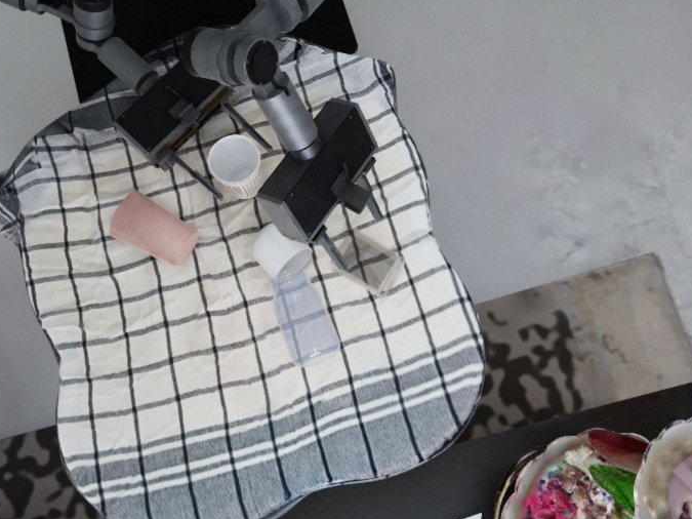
Estimate the real-world distance between the clear cup at pixel 378,263 and the clear plastic bottle at pixel 315,327. (Unit: centimetres) Roughly is fine. Answer: approximately 12 cm
distance camera the clear cup at pixel 378,263
(Unit: centimetres) Roughly is fine. Answer: approximately 111 cm
Kindly provide the distance between the pink plastic cup at pixel 170,244 and the checked paper cup at pixel 234,170. (Unit: centimetres) Roughly is fine. Answer: approximately 16 cm
